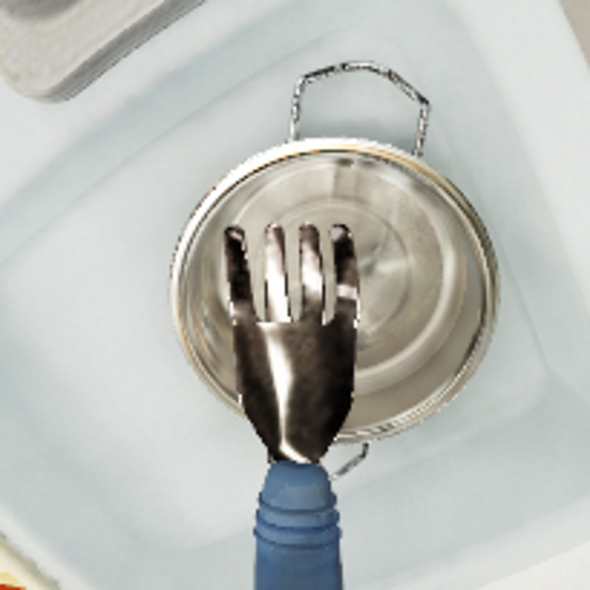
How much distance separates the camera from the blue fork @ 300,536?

Around 100 mm

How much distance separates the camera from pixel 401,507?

Around 186 mm

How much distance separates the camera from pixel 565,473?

Around 156 mm

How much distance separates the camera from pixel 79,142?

Around 114 mm

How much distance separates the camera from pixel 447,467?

Around 190 mm

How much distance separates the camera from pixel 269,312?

Around 106 mm

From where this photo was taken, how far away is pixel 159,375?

Around 202 mm

